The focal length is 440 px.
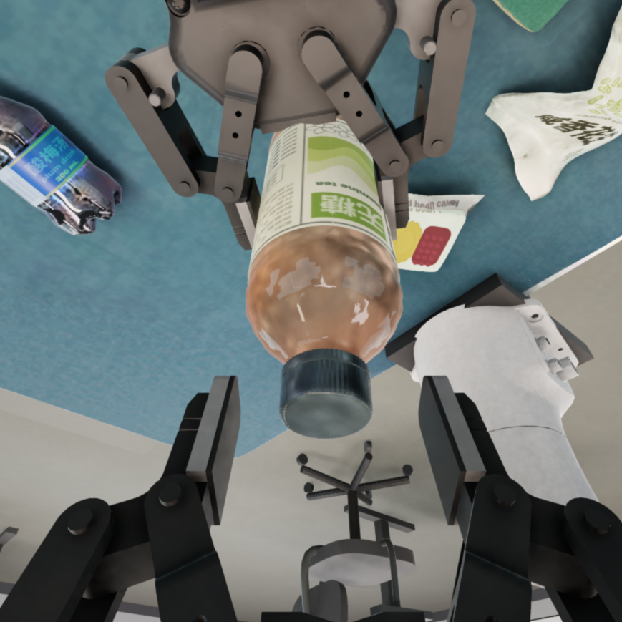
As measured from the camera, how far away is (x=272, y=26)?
14.0 centimetres

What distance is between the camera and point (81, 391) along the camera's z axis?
65.7 cm

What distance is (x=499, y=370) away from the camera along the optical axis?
1.485 ft

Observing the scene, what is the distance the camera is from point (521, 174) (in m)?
0.37

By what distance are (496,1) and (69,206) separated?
35.2cm

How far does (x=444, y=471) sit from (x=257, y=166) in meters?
0.32

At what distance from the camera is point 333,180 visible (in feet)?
0.61

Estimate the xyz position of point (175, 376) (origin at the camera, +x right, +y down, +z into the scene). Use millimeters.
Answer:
(-189, 86, 629)

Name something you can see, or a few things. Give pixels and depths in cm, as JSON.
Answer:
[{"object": "drink bottle", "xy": [45, 177], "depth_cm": 33.0}]

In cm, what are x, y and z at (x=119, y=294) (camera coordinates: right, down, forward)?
(-22.2, -2.2, 50.7)

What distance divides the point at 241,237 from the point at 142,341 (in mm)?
407

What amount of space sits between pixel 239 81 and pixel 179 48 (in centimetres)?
2.5

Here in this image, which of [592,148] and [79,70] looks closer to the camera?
[79,70]

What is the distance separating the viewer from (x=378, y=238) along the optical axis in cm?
17.0

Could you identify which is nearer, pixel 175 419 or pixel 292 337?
pixel 292 337

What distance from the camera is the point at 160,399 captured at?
67.3cm

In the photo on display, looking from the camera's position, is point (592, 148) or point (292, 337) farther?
point (592, 148)

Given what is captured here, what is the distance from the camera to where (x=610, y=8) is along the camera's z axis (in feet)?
0.94
